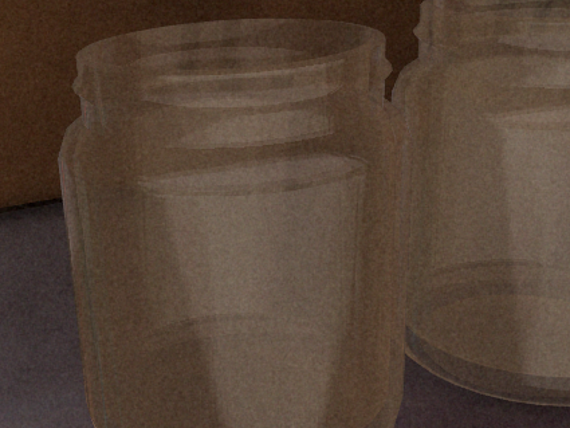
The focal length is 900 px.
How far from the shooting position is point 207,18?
0.289 m

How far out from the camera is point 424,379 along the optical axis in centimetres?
18.6

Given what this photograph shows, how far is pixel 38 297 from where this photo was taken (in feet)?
0.735

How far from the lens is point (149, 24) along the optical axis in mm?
282

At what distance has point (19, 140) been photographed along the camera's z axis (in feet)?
0.901

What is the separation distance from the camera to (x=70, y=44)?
27.3 cm

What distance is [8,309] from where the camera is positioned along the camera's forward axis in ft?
0.715
